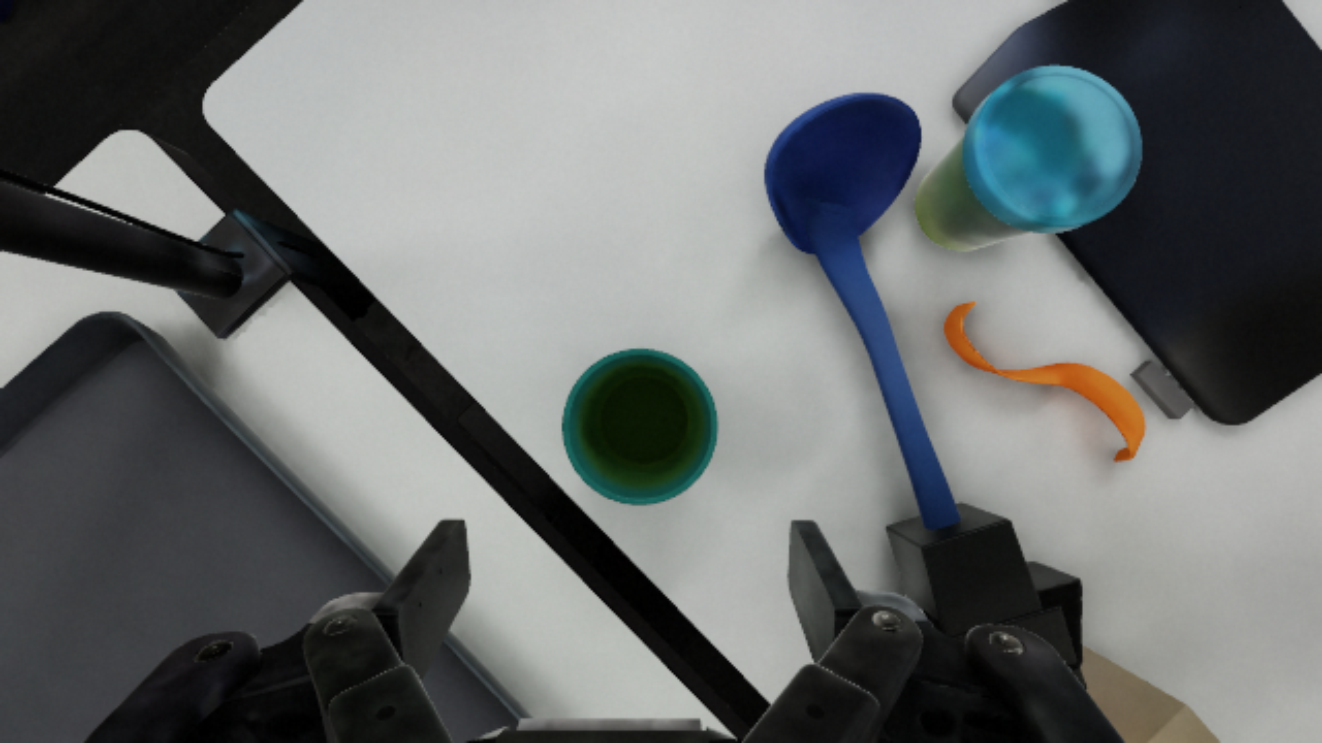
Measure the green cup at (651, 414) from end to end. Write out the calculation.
Real size ≈ 6.6 cm
Opposite edges: (584, 482), (695, 371)
Size in the image = √((695 - 584)² + (482 - 371)²) = 157 px
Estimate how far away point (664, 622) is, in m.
1.007
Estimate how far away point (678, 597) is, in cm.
30.6
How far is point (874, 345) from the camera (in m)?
0.288
